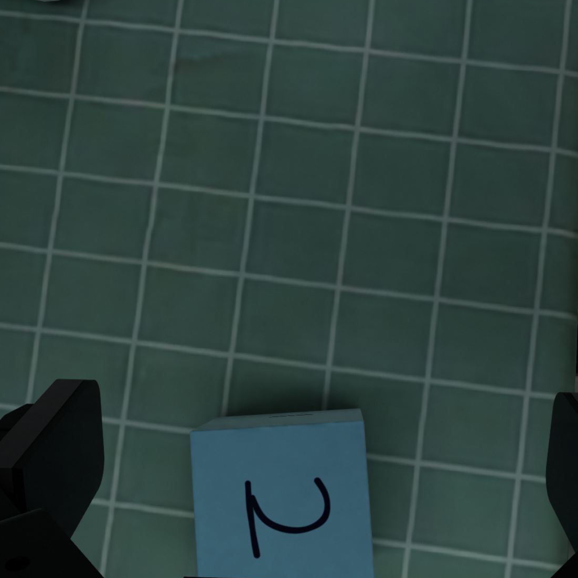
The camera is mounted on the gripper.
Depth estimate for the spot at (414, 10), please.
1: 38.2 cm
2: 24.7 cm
1

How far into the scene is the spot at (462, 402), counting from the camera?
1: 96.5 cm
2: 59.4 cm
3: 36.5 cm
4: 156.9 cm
3

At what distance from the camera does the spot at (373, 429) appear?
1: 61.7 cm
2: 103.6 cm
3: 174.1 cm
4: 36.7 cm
4

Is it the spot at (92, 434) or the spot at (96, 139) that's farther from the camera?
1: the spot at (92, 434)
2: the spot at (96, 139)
2

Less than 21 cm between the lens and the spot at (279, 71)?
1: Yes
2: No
2

